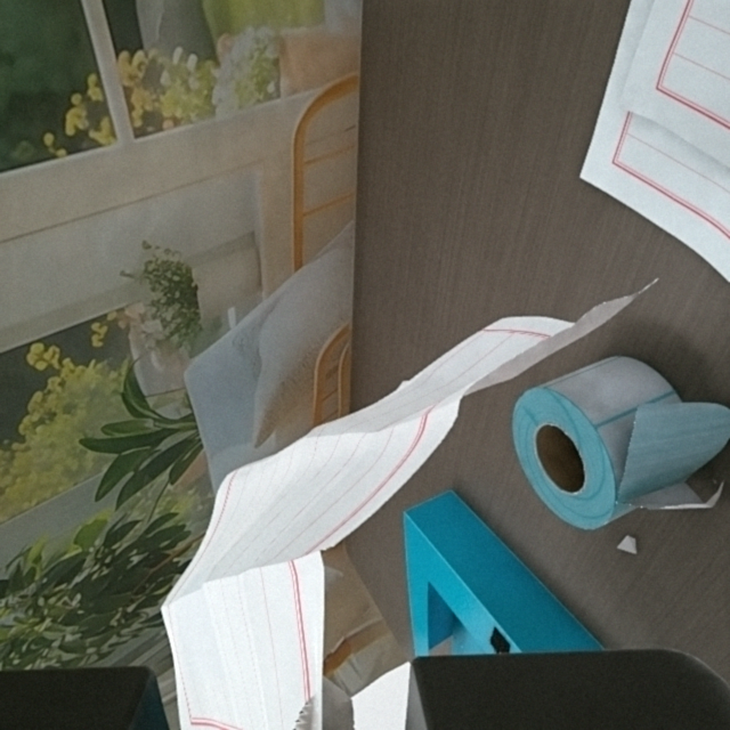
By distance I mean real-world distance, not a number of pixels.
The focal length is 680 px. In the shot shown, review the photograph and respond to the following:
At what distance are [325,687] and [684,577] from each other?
0.355m

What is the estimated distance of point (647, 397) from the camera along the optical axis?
0.376m

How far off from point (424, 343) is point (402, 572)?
1.341ft

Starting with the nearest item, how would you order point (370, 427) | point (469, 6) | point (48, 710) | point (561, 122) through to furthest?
point (48, 710) → point (370, 427) → point (561, 122) → point (469, 6)

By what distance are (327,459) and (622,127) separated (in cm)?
24.4

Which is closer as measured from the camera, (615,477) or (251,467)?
(251,467)

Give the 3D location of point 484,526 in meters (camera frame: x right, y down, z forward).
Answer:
(0.113, 0.153, 0.644)

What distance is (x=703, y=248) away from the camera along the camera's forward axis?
33.3 cm

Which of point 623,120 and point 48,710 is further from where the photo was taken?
point 623,120

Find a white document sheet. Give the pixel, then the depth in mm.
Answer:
(274, 655), 171 mm

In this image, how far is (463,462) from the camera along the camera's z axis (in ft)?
2.130

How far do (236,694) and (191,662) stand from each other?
0.204 ft

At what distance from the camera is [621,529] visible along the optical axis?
0.466m

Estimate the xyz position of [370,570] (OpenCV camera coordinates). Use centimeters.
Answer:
(0.8, 32.1, 106.1)

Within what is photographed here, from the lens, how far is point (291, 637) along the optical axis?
164 mm

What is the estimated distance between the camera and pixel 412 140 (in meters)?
0.549

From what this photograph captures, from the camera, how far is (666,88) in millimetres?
320

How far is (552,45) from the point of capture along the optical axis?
383mm

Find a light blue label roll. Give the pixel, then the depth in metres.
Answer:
[607,406], 0.369 metres
